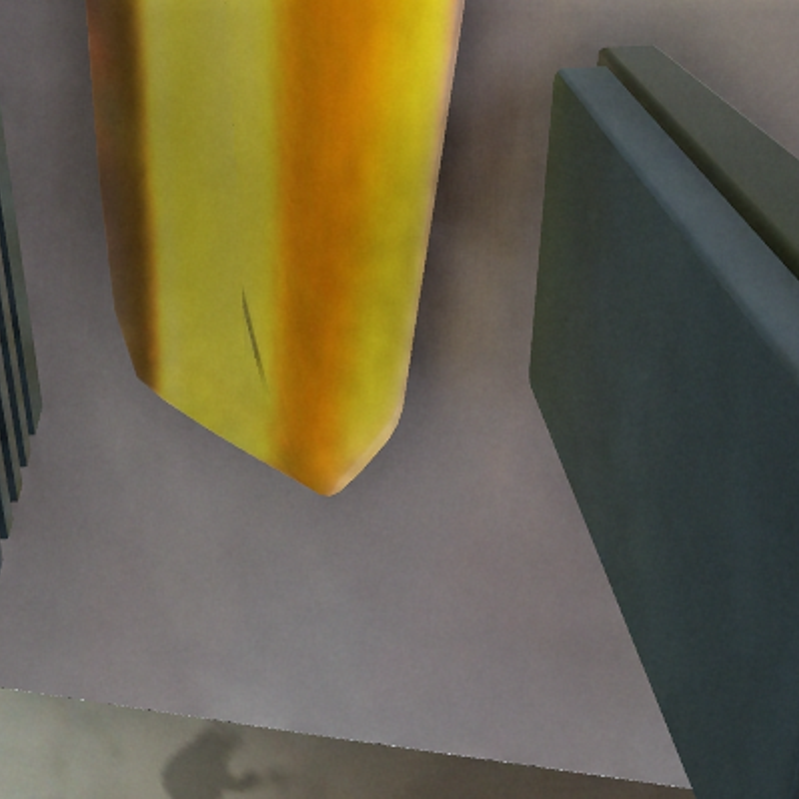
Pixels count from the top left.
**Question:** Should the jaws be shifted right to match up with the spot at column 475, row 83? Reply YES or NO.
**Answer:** YES

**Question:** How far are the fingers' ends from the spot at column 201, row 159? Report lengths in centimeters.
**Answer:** 0.9 centimeters, roughly.

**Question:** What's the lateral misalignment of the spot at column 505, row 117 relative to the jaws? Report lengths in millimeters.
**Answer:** It comes to 18 millimeters to the right.

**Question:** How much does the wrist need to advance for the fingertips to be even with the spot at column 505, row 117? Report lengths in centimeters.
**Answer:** The spot at column 505, row 117: 1.8 centimeters.

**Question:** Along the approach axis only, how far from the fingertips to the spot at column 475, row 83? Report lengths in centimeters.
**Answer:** 1.9 centimeters.

